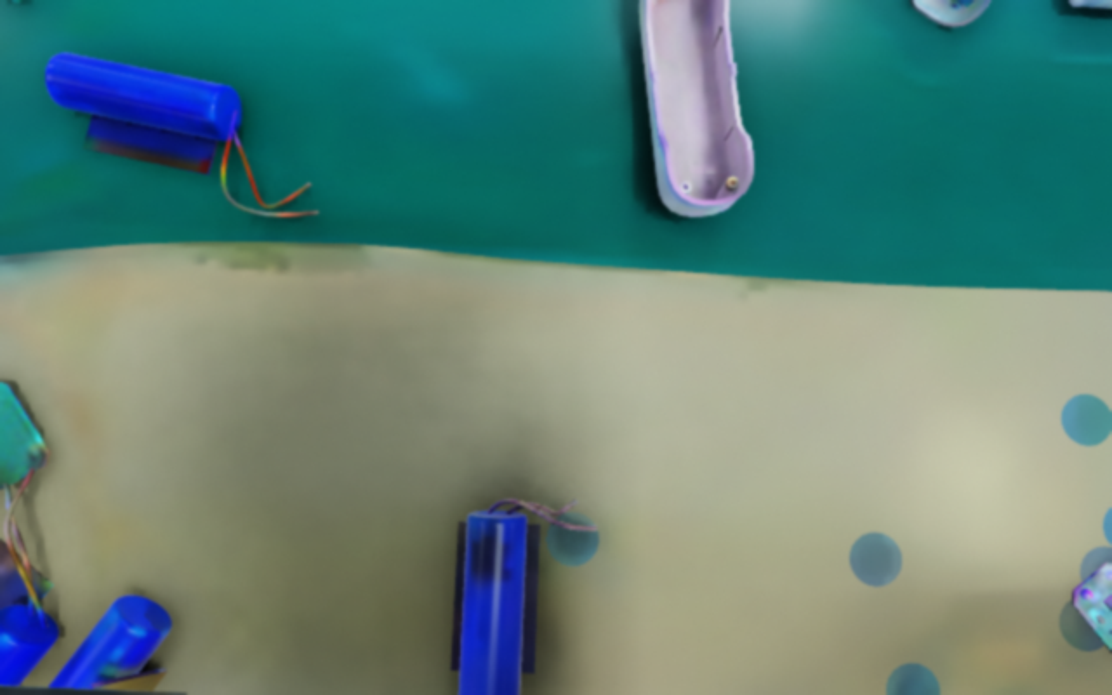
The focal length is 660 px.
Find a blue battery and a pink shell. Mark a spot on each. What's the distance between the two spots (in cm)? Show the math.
Blue battery: pixel (497, 555), depth ≈ 19.5 cm
Pink shell: pixel (718, 160), depth ≈ 23.3 cm
Offset in the image plane ≈ 14.7 cm
Depth offset = 23.3 - 19.5 = 3.8 cm
Distance = √(offset in the image plane² + depth offset²) = √(14.7² + 3.8²) = 15.2 cm
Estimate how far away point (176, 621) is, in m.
0.21
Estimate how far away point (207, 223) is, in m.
0.24
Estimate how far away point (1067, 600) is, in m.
0.21
